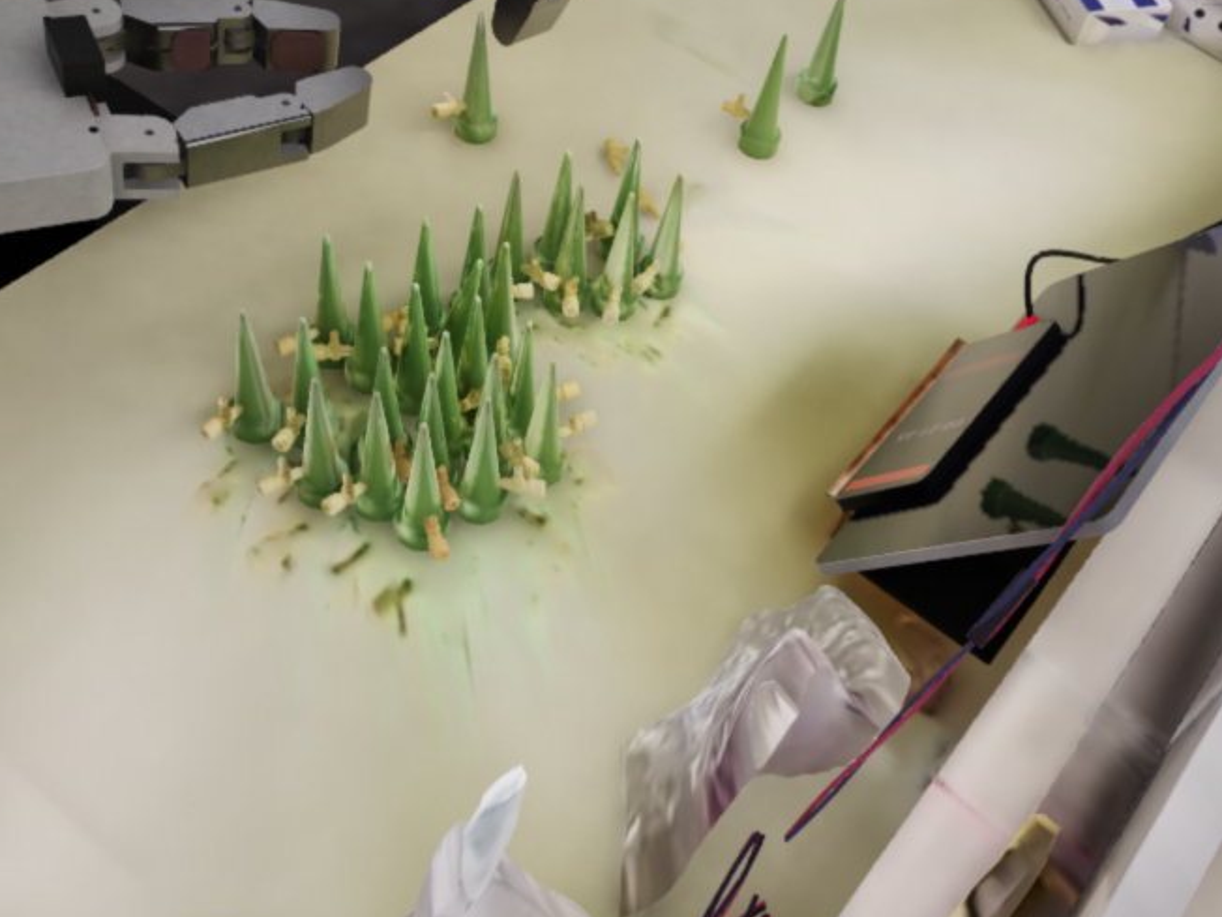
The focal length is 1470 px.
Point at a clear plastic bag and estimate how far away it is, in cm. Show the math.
Pixel: (797, 691)
Edge pixels: (626, 814), (879, 632)
Apparent size = √((879 - 626)² + (814 - 632)²) = 312 px
Physical size ≈ 15.2 cm
Distance = focal length × physical size / apparent size = 1470 × 15.2 / 312 = 71.6 cm
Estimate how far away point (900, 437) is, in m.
0.837
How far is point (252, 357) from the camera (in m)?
0.791
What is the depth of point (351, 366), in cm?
86.2
